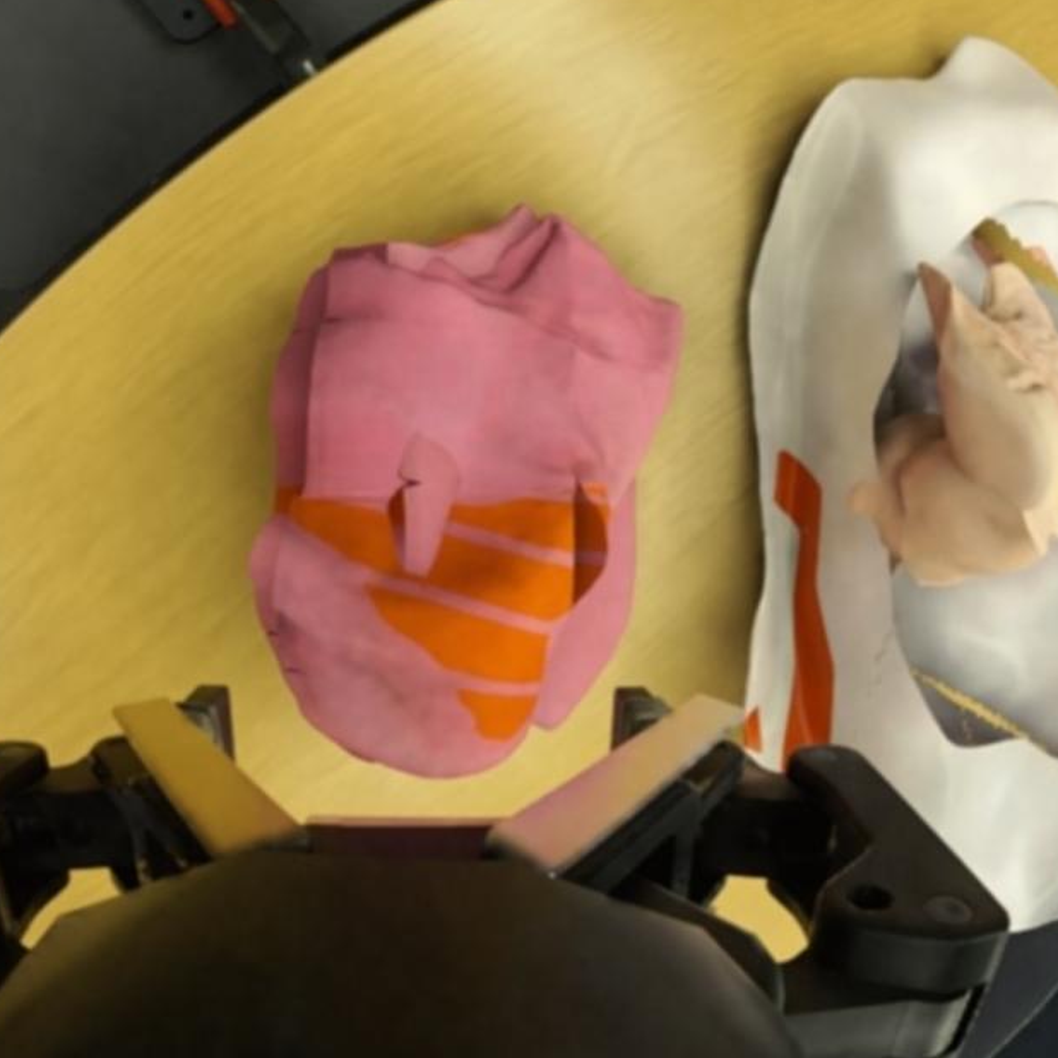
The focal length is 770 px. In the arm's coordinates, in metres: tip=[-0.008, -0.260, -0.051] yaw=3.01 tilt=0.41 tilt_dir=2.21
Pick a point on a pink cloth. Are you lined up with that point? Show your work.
Pink cloth: pixel (490, 432)
Spot straight below the gripper: (406, 678)
Error right in the image ≈ 0.035 m
Error up in the image ≈ 0.050 m
Image right, in the arm's axes = (cos(yaw), sin(yaw)) = (cos(3.01), sin(3.01)) = (-0.991, 0.131)
Image up, in the arm's axes = (-sin(yaw), cos(yaw)) = (-0.131, -0.991)
Move = error right · image right + error up · image up = 0.035 · (-0.991, 0.131) + 0.050 · (-0.131, -0.991) = (-0.041, -0.045) m
New position = tip + move = (-0.008, -0.260) + (-0.041, -0.045) = (-0.049, -0.305) m
Length of the move = √((-0.041)² + (-0.045)²) = 0.061 m
Lined up (within 0.02 m)? 0.061 ≥ 0.02, so no
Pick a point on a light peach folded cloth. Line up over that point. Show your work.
Light peach folded cloth: pixel (956, 512)
Spot straight below the gripper: (406, 678)
Error right in the image ≈ 0.194 m
Error up in the image ≈ 0.029 m
Image right, in the arm's axes = (cos(yaw), sin(yaw)) = (cos(3.01), sin(3.01)) = (-0.991, 0.131)
Image up, in the arm's axes = (-sin(yaw), cos(yaw)) = (-0.131, -0.991)
Move = error right · image right + error up · image up = 0.194 · (-0.991, 0.131) + 0.029 · (-0.131, -0.991) = (-0.196, -0.003) m
New position = tip + move = (-0.008, -0.260) + (-0.196, -0.003) = (-0.204, -0.263) m
Length of the move = √((-0.196)² + (-0.003)²) = 0.196 m
Lined up to begin with (within 0.02 m)? 0.196 ≥ 0.02, so no
